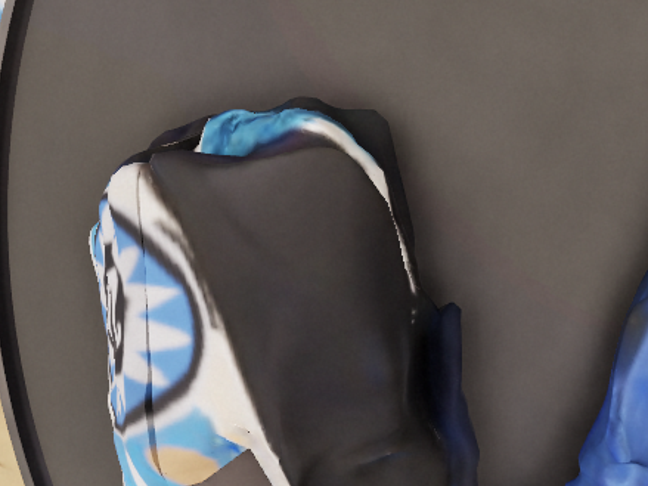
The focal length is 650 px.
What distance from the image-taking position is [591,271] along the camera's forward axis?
17.4cm

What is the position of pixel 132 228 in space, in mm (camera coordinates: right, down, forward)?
(-45, -4, 147)

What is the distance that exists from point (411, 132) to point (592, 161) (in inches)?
2.08

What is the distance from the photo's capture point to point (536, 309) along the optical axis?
0.179 meters

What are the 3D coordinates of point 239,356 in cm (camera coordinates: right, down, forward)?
(-1.8, 2.5, 14.0)

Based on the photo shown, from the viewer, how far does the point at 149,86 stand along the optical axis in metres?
0.209

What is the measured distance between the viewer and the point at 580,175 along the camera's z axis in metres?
0.174

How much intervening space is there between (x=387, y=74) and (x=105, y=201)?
0.088m

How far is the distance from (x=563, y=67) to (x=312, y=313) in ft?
0.337

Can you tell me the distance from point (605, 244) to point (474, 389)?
0.187ft

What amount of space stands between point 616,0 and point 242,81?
11.6 cm

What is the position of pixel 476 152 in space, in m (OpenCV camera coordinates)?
(0.043, -0.026, 0.182)

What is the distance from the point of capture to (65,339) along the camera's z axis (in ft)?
0.732

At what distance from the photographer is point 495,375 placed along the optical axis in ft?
0.600

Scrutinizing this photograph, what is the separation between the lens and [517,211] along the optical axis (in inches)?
7.05

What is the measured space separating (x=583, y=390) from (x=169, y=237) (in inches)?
4.84

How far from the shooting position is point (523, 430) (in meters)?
0.181

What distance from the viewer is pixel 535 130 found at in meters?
0.177
